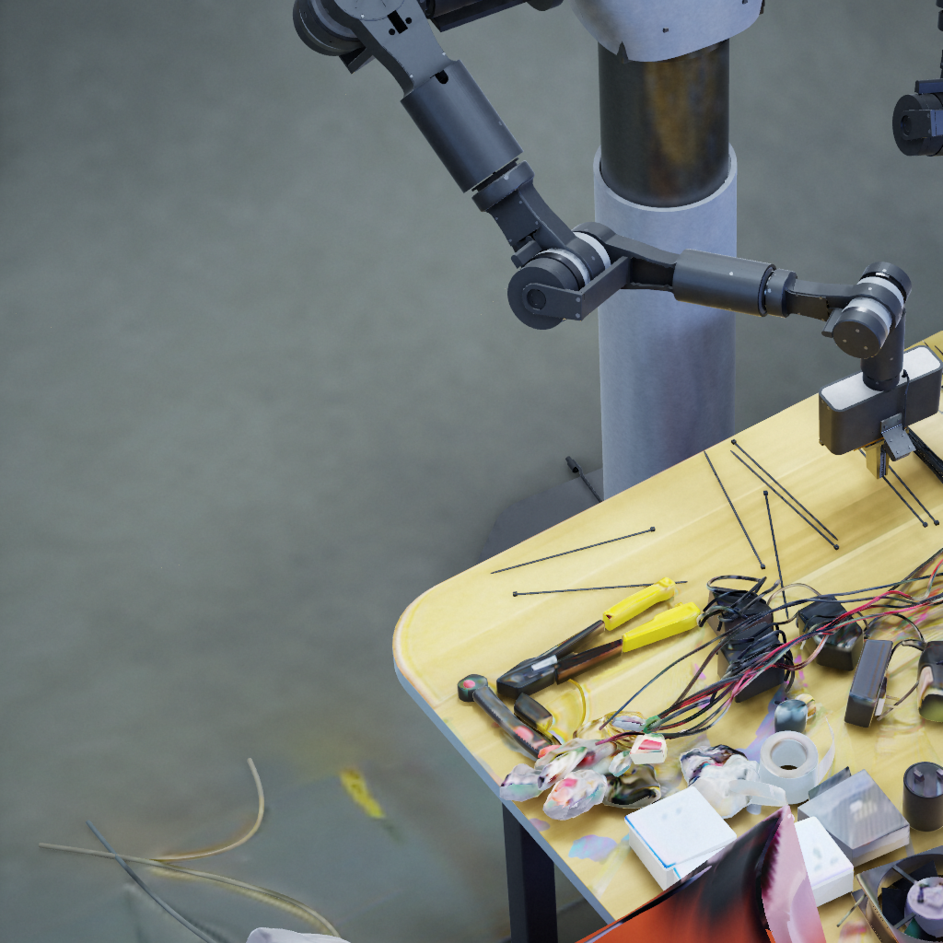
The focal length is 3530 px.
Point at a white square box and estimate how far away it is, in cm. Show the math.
Location: (674, 835)
Opposite edges: (639, 857), (711, 805)
Span in pixels = √((711 - 639)² + (857 - 805)²) = 89 px
Actual span ≈ 9.4 cm
Distance from the camera = focal length · actual span / span in pixels = 3530 · 9.4 / 89 = 372.8 cm
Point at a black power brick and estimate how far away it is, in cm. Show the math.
Location: (875, 687)
Opposite edges: (867, 727), (886, 640)
Span in pixels = √((886 - 867)² + (727 - 640)²) = 89 px
Actual span ≈ 10.0 cm
Distance from the camera = focal length · actual span / span in pixels = 3530 · 10.0 / 89 = 396.6 cm
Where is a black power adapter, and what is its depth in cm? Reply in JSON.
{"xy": [927, 662], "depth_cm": 386.2}
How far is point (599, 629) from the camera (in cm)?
395.6
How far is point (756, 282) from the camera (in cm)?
388.7
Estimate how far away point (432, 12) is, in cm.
400.3
